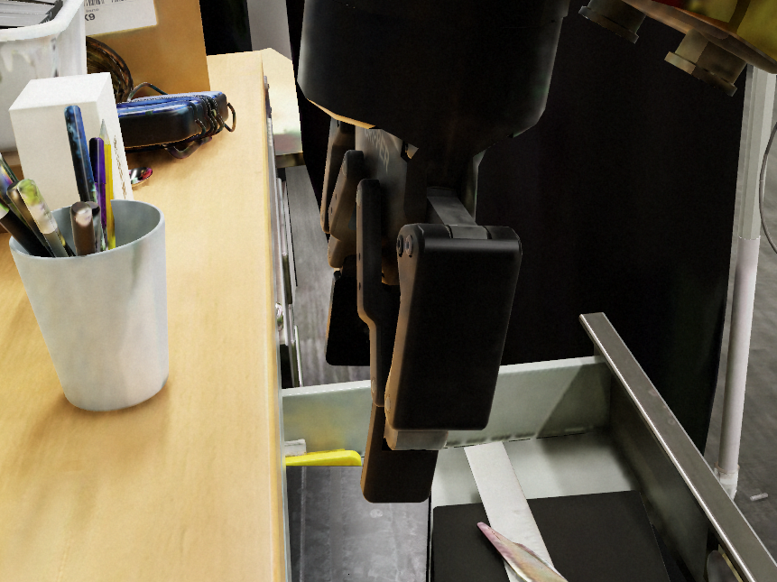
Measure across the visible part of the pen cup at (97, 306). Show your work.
Actual span ≈ 6.6 cm
Edge pixels: (35, 315), (166, 297)
Span in pixels = √((166 − 35)² + (315 − 297)²) = 132 px
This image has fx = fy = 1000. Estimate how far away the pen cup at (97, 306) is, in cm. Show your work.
Depth = focal length × actual span / span in pixels = 1000 × 6.6 / 132 = 50.0 cm
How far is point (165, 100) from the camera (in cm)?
88.8
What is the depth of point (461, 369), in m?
0.26
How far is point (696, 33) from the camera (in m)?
0.27
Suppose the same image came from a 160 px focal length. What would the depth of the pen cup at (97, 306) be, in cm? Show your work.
Depth = focal length × actual span / span in pixels = 160 × 6.6 / 132 = 8.0 cm
